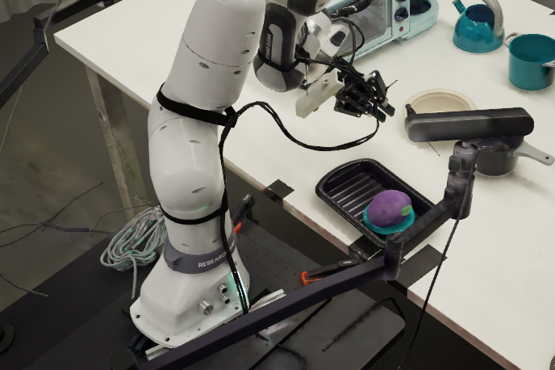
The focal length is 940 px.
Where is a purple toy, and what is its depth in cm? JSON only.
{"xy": [389, 208], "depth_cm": 175.7}
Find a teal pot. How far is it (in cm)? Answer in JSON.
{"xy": [526, 64], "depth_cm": 202.5}
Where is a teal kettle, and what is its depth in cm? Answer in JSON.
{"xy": [486, 27], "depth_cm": 216.4}
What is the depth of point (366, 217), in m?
1.805
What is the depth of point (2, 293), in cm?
279.3
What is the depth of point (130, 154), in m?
2.568
